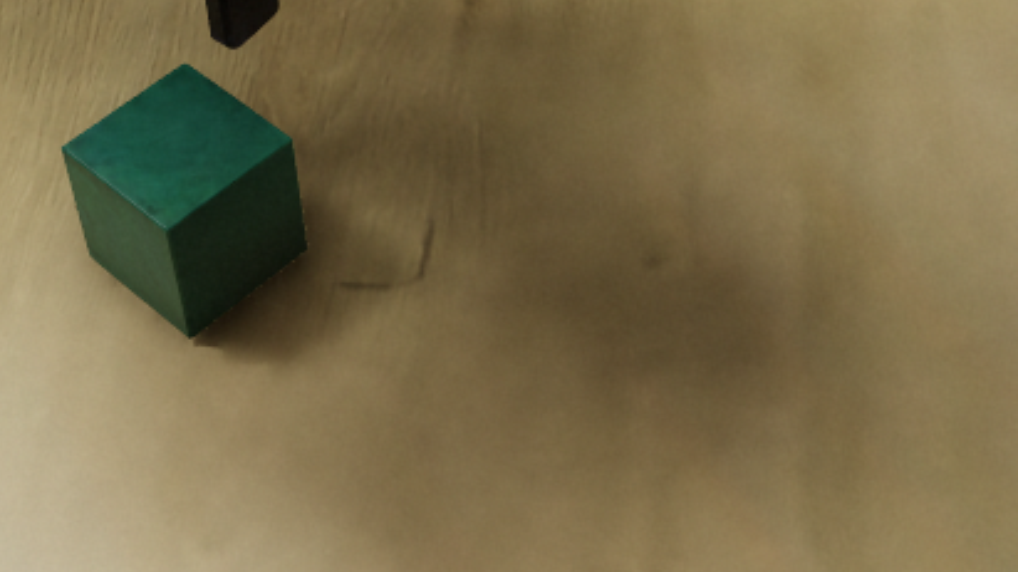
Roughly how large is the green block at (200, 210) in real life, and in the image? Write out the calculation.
Actual size: about 7.0 cm
Endpoints: (120, 106), (259, 287)
Size in the image = sqrt((259 - 120)^2 + (287 - 106)^2) = 228 px
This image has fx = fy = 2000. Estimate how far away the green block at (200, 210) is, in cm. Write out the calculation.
Distance from the camera = focal length * actual size / size in the image = 2000 * 7.0 / 228 = 61.4 cm
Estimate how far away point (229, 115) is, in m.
0.604
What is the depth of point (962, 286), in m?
0.606
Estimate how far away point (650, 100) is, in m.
0.670
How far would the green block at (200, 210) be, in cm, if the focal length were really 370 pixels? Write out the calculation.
Distance from the camera = focal length * actual size / size in the image = 370 * 7.0 / 228 = 11.4 cm
